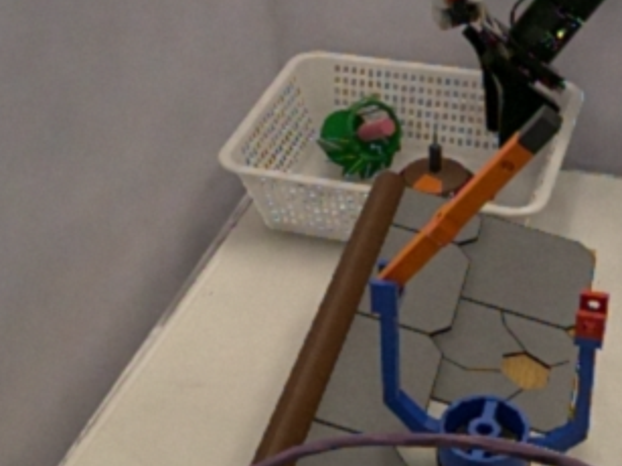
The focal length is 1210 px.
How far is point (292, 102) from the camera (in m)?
1.427
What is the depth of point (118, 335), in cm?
123.3
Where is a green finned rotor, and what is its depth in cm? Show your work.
Position in the image: (343, 126)
Opposite edges: (328, 156), (398, 121)
Size in pixels = √((398 − 328)² + (156 − 121)²) = 78 px
Real size ≈ 9.4 cm
Distance = focal length × real size ÷ size in pixels = 1210 × 9.4 ÷ 78 = 145.8 cm
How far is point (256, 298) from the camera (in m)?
1.248
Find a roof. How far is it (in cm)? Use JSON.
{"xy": [428, 252], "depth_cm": 76.9}
